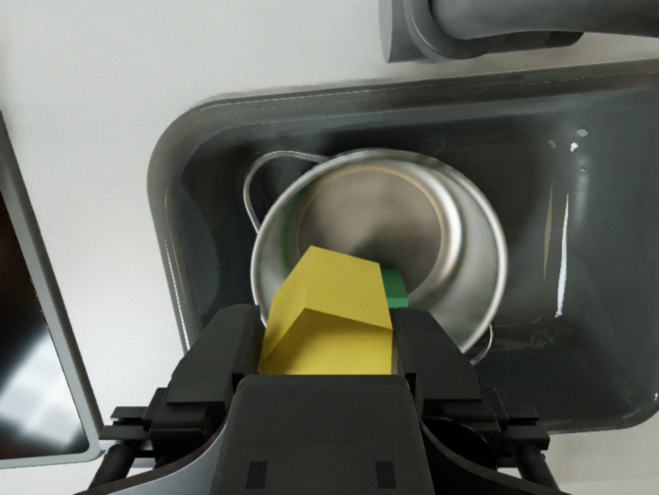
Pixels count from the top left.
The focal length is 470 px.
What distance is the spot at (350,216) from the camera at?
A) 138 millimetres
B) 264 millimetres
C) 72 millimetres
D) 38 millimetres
B) 264 millimetres
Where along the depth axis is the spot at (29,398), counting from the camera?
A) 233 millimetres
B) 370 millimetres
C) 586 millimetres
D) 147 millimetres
A) 233 millimetres
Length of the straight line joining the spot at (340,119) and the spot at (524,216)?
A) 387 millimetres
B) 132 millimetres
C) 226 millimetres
B) 132 millimetres
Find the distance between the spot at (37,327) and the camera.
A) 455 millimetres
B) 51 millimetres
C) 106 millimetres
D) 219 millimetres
D) 219 millimetres
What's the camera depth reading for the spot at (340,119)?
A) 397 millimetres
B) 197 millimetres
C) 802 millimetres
B) 197 millimetres
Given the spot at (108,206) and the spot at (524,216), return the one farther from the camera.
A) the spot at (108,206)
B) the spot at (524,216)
B) the spot at (524,216)
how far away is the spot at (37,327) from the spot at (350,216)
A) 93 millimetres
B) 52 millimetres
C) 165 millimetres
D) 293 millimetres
C) 165 millimetres
